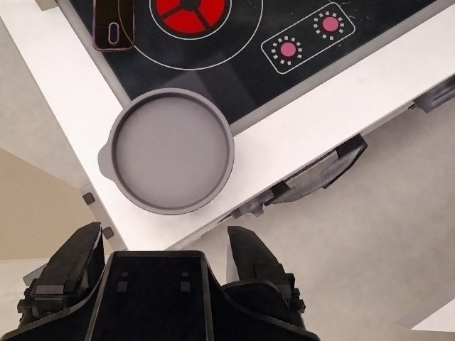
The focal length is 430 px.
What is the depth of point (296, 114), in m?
0.308
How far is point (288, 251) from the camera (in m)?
0.955
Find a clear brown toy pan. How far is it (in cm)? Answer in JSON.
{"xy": [119, 8], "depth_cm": 29.8}
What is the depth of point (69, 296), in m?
0.144
